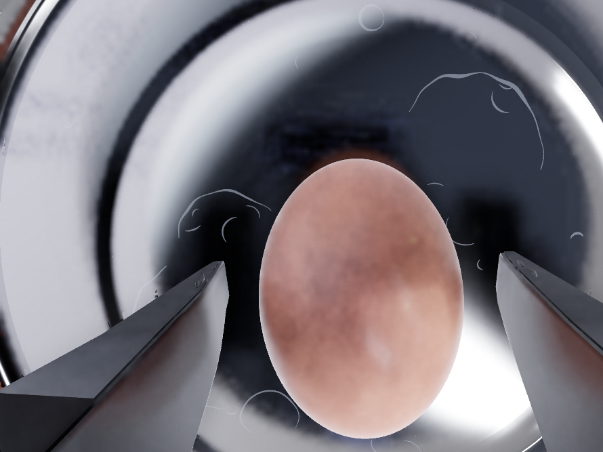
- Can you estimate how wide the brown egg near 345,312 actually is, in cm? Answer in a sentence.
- The true width of the brown egg near 345,312 is 4 cm.
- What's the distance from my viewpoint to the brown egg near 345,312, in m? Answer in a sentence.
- The depth of the brown egg near 345,312 is 0.11 m.
